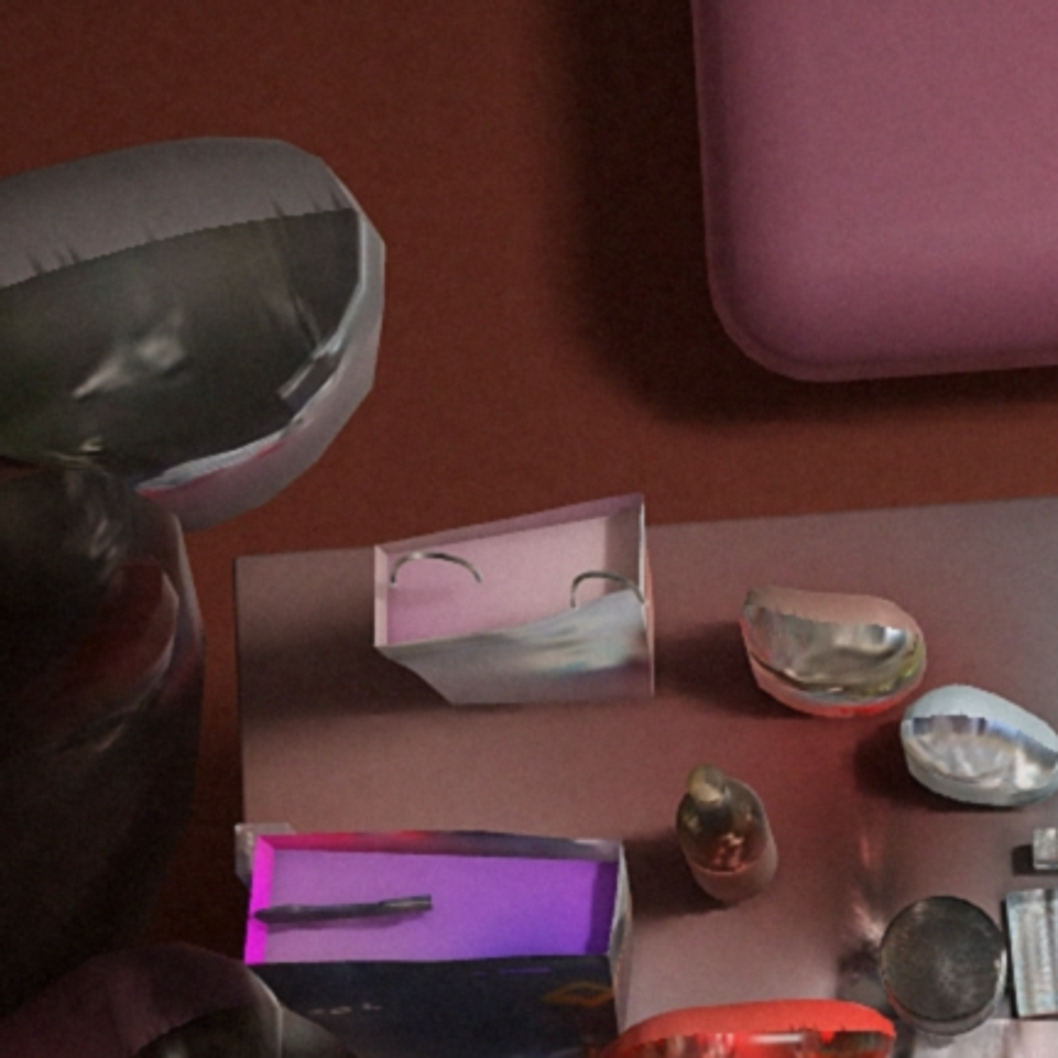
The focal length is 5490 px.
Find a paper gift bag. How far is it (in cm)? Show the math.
Pixel: (503, 591)
Edge pixels: (374, 603), (651, 596)
Size in the image = √((651 − 374)² + (603 − 596)²) = 277 px
True size ≈ 23.2 cm
Depth = focal length × true size / size in the image = 5490 × 23.2 / 277 = 459.8 cm
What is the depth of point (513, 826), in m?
4.652
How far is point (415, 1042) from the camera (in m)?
4.540
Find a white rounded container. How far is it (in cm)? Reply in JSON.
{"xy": [1015, 748], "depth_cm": 455.5}
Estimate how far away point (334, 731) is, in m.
4.678
